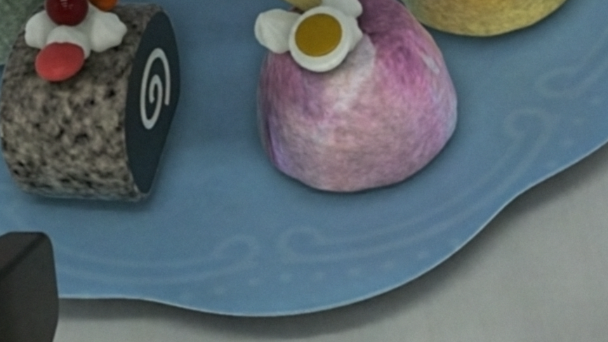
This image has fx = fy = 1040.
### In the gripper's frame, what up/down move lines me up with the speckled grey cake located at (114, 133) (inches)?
1.4 inches down.

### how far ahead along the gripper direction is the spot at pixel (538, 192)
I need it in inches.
Around 6.3 inches.

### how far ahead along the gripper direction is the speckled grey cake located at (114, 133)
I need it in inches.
Around 5.5 inches.

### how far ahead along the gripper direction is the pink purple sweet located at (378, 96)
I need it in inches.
Around 5.8 inches.

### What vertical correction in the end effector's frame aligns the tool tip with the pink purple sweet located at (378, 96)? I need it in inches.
1.1 inches down.

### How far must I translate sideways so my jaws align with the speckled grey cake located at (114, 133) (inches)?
2.5 inches left.

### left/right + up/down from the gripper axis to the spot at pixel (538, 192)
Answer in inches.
1.7 inches right, then 2.3 inches down.

